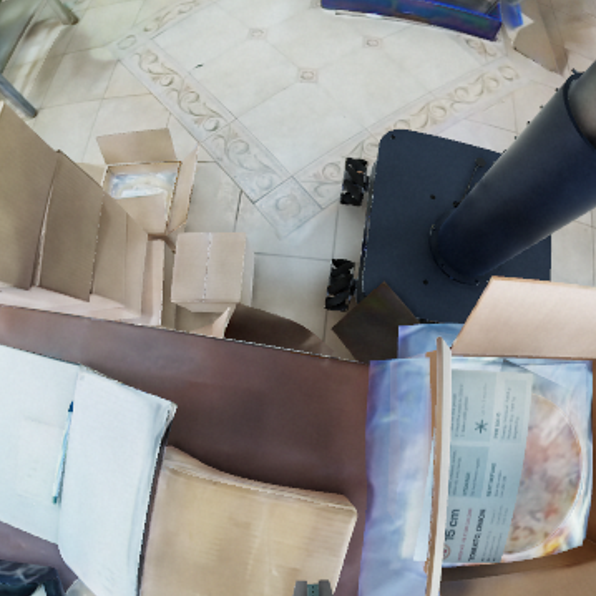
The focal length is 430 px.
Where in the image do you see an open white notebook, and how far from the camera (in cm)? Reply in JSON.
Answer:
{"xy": [92, 493], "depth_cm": 38.4}

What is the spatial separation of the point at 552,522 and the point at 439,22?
5.763 feet

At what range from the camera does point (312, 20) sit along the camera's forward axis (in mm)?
1447

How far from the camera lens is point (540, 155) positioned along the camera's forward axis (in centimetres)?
48.4

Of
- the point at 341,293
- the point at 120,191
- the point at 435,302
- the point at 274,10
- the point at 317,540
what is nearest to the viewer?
the point at 317,540

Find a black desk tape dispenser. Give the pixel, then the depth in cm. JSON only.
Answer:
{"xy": [7, 573], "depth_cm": 38.1}

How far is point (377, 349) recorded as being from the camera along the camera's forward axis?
0.911m

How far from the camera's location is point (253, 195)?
1299 mm

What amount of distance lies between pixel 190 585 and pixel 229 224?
1.064 meters

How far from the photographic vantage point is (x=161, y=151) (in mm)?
1112

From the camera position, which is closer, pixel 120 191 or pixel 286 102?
pixel 120 191

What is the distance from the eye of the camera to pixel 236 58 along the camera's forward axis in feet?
4.639

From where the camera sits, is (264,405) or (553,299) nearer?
(553,299)

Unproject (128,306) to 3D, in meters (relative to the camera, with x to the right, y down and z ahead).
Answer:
(-0.405, 0.008, 0.972)

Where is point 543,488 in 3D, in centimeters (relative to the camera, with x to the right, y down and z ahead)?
(19.3, 13.9, 26.8)

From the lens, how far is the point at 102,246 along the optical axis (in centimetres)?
78.9

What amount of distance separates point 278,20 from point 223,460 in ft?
5.353

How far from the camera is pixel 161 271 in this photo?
42.81 inches

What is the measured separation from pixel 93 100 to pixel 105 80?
9.9cm
